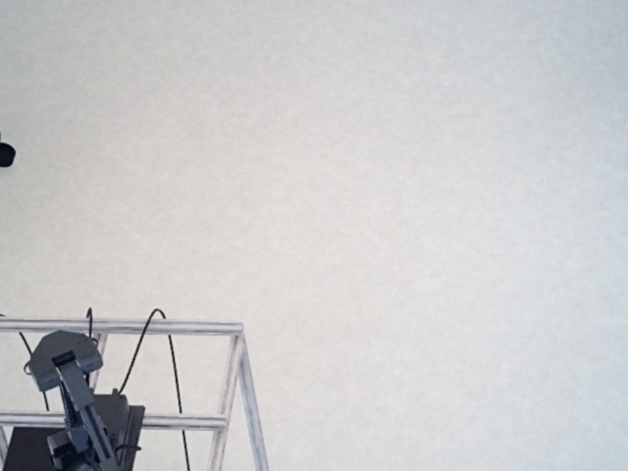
The depth at the spot at pixel (127, 436) is thirteen feet.
Along the camera's viewing axis, the spot at pixel (42, 356) is eleven feet out.
From the camera's viewpoint, the farther of the spot at pixel (79, 341) and the spot at pixel (13, 437) is the spot at pixel (13, 437).
The spot at pixel (35, 381) is at a depth of eleven feet.
Along the camera's viewing axis, the spot at pixel (51, 364) is eleven feet out.
The distance between the lens and the spot at pixel (218, 417) is thirteen feet.
